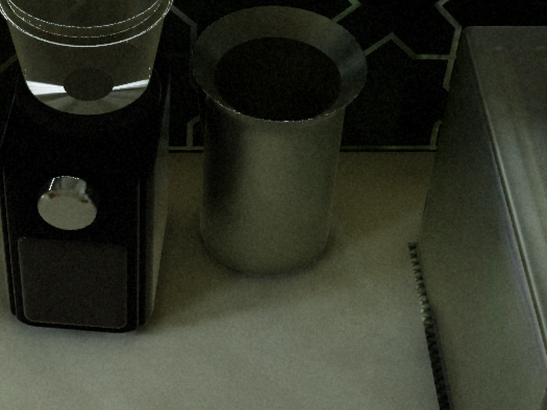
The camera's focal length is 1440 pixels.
> Of the two, the coffee grinder @ (80,85) and the metal container @ (305,82), which is closest to the camera?
A: the metal container B: the coffee grinder
B
> Of the two, pixel (327,386) and pixel (514,102), which is closest to the camera?
A: pixel (327,386) B: pixel (514,102)
B
> Of the two, pixel (498,301) and pixel (315,205), which is closest to the camera?
A: pixel (498,301) B: pixel (315,205)
A
> distance camera pixel (0,149)
A: 241.4 centimeters B: 99.9 centimeters C: 375.2 centimeters D: 155.3 centimeters
B
> Give me the direct distance from the metal container @ (305,82) to the coffee grinder @ (80,85).
A: 22.1 centimeters B: 70.3 centimeters C: 12.4 centimeters D: 39.4 centimeters
A
> distance camera pixel (73,409)
A: 105.5 centimeters B: 71.7 centimeters C: 48.7 centimeters D: 155.4 centimeters
A
> Looking at this photo, what's the depth of pixel (116,252)?
A: 103.1 centimeters B: 64.3 centimeters
A
